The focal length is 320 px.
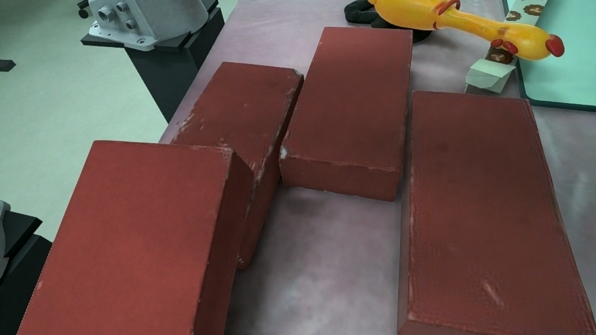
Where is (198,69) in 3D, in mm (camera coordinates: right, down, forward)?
(-184, -181, 593)

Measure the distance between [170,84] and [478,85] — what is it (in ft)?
1.772

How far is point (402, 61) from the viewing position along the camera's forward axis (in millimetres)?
384

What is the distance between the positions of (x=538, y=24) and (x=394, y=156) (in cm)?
39.1

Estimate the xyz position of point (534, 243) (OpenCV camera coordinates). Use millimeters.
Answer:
(175, 56, 238)

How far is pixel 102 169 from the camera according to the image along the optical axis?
0.792 ft

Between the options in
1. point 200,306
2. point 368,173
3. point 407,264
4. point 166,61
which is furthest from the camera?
point 166,61

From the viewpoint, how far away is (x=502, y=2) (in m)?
0.540

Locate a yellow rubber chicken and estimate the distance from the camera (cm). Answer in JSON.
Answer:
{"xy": [521, 43], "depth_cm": 36.0}

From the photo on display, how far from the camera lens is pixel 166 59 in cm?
59.1

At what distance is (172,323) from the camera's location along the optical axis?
0.194 meters

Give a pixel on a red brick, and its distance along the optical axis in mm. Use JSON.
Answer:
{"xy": [346, 84], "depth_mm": 368}

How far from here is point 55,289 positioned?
21.4cm

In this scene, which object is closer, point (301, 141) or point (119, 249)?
point (119, 249)

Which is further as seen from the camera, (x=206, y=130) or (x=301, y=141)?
(x=206, y=130)

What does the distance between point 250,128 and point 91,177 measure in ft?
0.497

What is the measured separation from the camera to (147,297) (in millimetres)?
202

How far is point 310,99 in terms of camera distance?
0.359 m

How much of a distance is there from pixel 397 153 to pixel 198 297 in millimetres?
208
